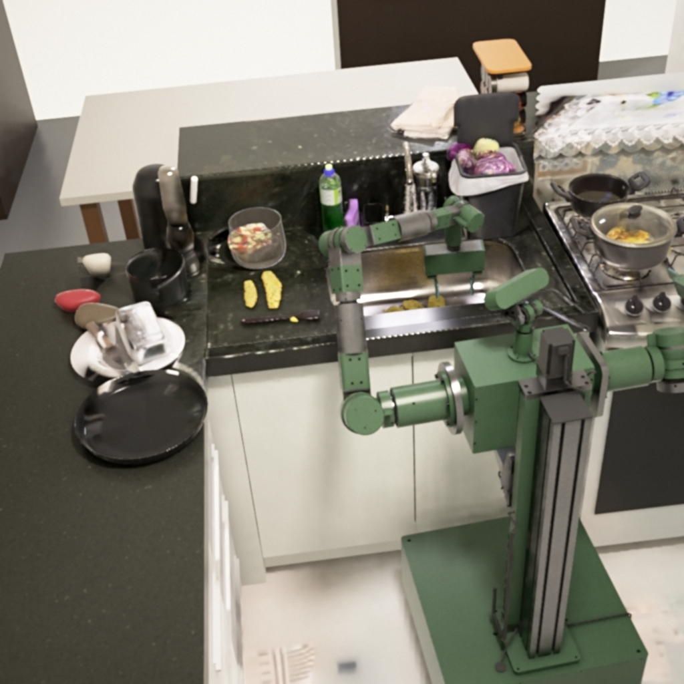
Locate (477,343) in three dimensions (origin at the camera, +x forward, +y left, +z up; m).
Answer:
(2.136, -0.307, -0.004)

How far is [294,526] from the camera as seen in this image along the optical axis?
272.6cm

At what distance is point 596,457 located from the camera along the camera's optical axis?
259.0 centimetres

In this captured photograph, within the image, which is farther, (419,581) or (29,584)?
(419,581)

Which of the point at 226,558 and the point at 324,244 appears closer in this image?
the point at 324,244

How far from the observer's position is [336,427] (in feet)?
8.23

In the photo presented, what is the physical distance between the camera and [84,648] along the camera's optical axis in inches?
65.25

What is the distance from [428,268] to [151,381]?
29.93 inches

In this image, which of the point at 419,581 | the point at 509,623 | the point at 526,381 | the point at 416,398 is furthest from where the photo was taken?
the point at 419,581

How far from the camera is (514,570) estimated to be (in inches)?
87.47

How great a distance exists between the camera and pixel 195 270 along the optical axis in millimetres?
2579

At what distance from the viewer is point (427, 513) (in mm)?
2757

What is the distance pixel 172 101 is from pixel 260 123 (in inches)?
45.52

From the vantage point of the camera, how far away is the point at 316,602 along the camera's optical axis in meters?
2.80

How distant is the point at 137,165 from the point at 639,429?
199.8 cm

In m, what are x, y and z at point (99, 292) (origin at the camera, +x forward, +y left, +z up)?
(2.541, 0.655, 0.134)

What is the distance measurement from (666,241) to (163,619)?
59.37 inches

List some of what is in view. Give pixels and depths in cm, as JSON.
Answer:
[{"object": "green dish soap bottle", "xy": [328, 213], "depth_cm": 264.6}, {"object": "clear butter dish", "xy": [134, 328], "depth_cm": 228.0}, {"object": "white lace cloth", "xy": [591, 106], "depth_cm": 282.1}, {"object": "black frying pan", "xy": [117, 423], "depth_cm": 211.1}]
